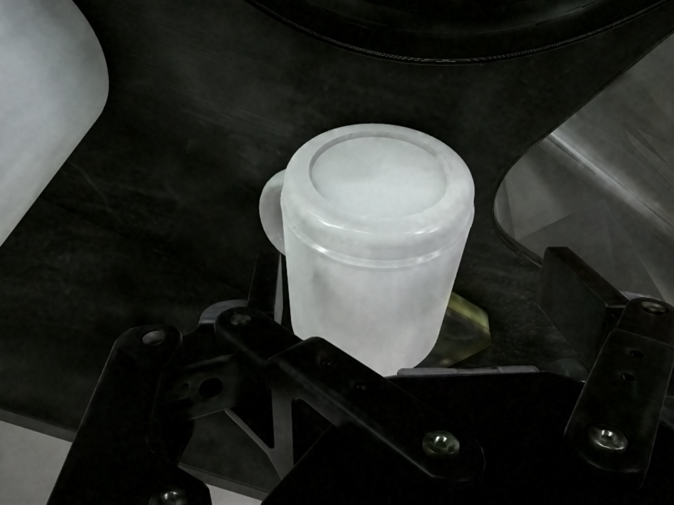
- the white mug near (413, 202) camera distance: 6 in
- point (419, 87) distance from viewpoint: 7 in
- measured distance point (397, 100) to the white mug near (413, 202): 2 in
